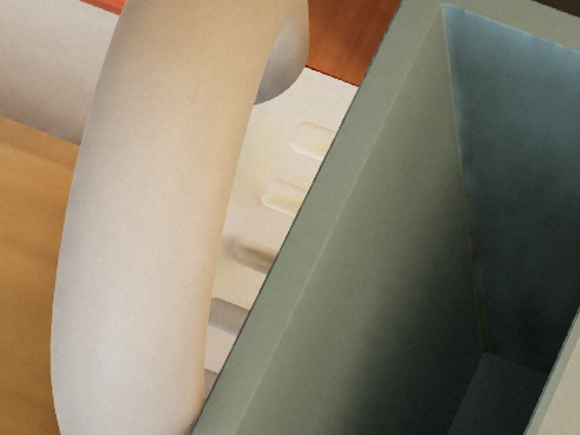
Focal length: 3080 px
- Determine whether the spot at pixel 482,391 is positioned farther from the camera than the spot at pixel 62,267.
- yes
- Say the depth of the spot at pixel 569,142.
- 591mm or so.
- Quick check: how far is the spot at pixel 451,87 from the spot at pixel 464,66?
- Estimated: 8mm.
